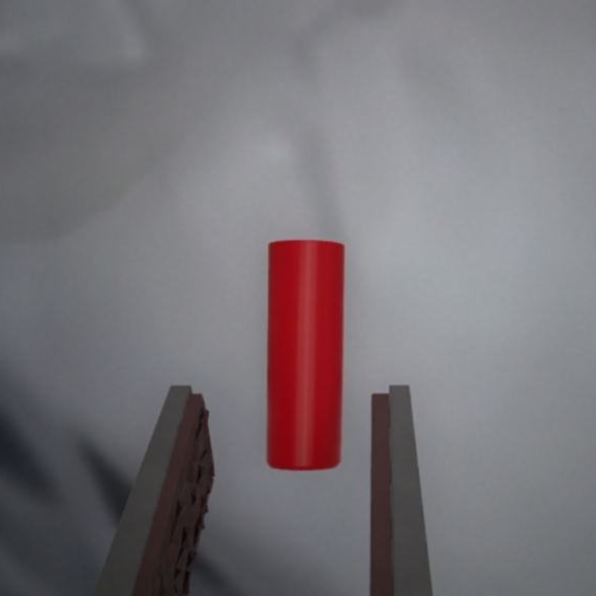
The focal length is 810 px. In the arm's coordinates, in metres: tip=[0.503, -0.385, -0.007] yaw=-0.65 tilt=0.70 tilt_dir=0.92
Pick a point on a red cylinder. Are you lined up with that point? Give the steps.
Red cylinder: at (293, 411)
Where the gripper would land if lowered vertically: (297, 427)
Gap right in the picture ≈ -0.001 m
Gap up in the picture ≈ 0.003 m
Picture right, in the arm's axes = (cos(yaw), sin(yaw)) = (cos(-0.65), sin(-0.65)) = (0.796, -0.605)
Picture up, in the arm's axes = (-sin(yaw), cos(yaw)) = (0.605, 0.796)
Move = gap right · picture right + gap up · picture up = -0.001 · (0.796, -0.605) + 0.003 · (0.605, 0.796) = (0.001, 0.003) m
Target = tip + move = (0.503, -0.385) + (0.001, 0.003) = (0.504, -0.382) m
Distance to move = √(0.001² + 0.003²) = 0.003 m
Lined up (within 0.02 m)? 0.003 < 0.02, so yes
